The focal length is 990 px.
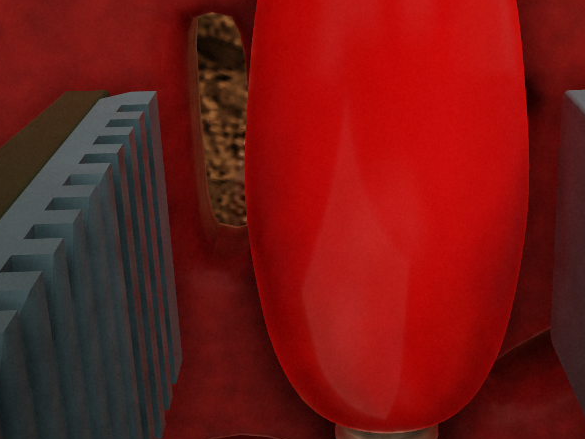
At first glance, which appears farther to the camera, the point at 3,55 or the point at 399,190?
the point at 3,55

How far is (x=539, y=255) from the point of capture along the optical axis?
100 mm

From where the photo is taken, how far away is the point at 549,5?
3.55 inches

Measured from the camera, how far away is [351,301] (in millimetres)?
77

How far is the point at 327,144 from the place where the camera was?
7.2 cm

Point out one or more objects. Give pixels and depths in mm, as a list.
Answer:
- red candle bulb (364,6): 68 mm

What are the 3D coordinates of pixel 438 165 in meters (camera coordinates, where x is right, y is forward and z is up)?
(0.011, 0.071, 0.004)

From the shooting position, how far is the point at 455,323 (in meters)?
0.08

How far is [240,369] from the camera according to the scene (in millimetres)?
106

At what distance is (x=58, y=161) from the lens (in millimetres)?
63

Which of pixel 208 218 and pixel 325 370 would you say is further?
pixel 208 218

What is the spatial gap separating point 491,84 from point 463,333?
0.02 metres

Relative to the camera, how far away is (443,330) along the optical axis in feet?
0.26

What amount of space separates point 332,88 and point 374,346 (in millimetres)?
21

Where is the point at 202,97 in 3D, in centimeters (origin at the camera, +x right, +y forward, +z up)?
(-3.2, 36.0, 4.4)

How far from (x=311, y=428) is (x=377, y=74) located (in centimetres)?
5.1

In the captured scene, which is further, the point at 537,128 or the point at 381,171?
the point at 537,128
